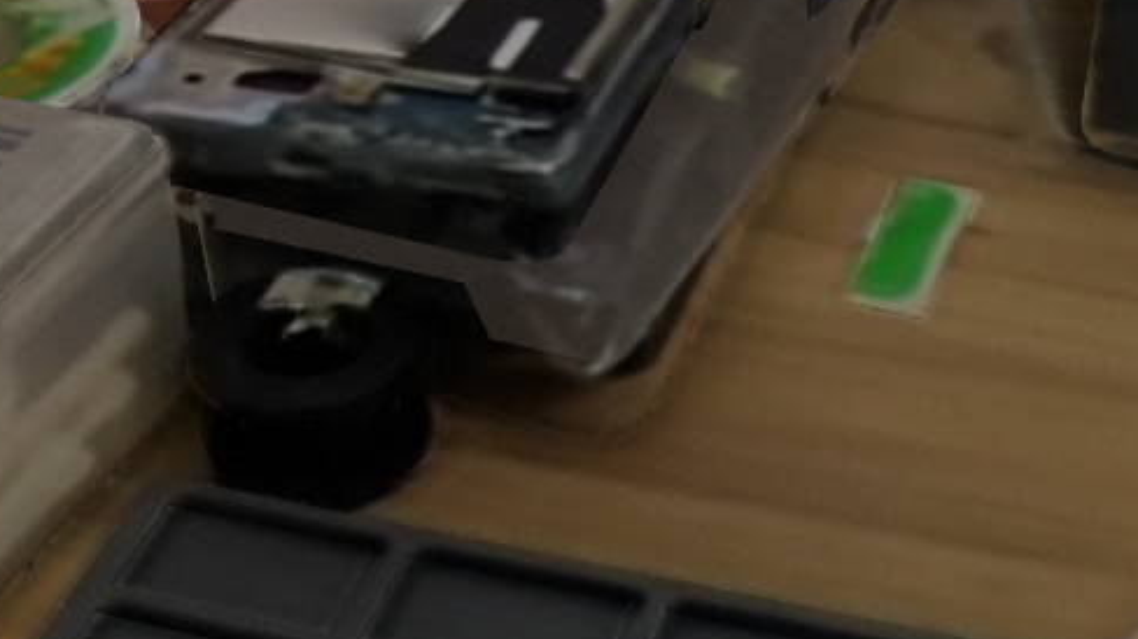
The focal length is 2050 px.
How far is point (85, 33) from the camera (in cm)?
31.0
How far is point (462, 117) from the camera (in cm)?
27.2
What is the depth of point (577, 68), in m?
0.278
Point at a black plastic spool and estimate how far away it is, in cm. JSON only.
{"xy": [315, 367], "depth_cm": 28.5}
